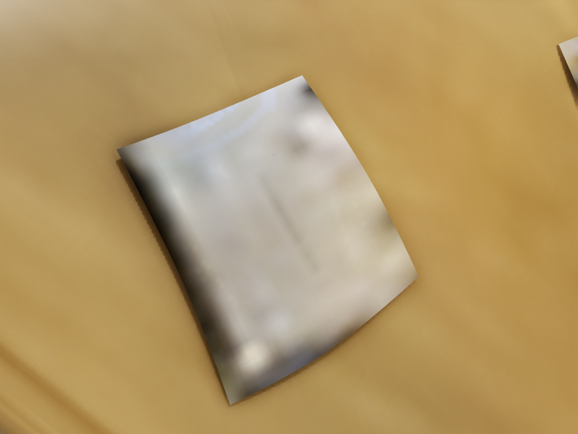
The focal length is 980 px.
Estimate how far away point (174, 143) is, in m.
0.326
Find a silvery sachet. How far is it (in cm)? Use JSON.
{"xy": [302, 217], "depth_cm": 33.4}
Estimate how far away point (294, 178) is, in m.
0.336
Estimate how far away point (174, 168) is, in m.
0.323
